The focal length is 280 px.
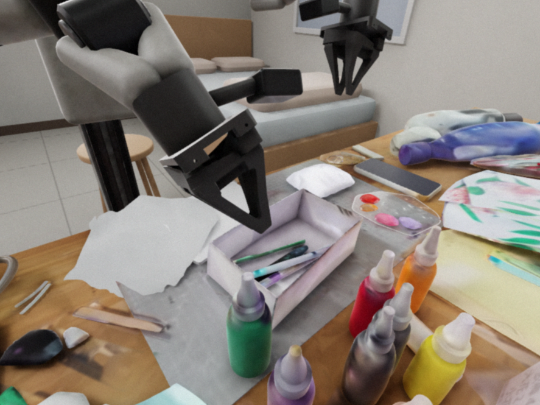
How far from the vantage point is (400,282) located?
0.973 ft

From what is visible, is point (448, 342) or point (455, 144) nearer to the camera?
point (448, 342)

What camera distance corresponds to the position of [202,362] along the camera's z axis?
0.26 m

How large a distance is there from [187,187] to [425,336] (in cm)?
25.7

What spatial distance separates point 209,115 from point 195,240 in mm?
213

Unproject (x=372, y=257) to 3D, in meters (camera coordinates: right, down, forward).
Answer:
(0.140, 0.075, 0.376)

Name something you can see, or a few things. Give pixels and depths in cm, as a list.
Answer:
- black paint bottle (363, 369): 20.3 cm
- large white sheet (120, 244): 37.8 cm
- blue-purple bottle (497, 139): 59.9 cm

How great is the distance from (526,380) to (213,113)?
0.32 meters

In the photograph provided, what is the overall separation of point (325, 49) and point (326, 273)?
1.178 feet

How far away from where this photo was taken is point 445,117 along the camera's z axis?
0.66 m

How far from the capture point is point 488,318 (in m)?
0.30

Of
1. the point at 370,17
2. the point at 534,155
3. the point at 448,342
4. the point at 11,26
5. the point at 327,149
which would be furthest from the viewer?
the point at 327,149

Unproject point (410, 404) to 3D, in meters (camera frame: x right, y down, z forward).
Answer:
(0.076, 0.109, 0.150)

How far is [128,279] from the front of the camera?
1.105 ft

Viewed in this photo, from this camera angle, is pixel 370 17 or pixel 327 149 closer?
pixel 370 17

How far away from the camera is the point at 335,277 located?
1.137ft

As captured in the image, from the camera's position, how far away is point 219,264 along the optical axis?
1.004 feet

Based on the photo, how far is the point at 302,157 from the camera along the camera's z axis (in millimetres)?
1972
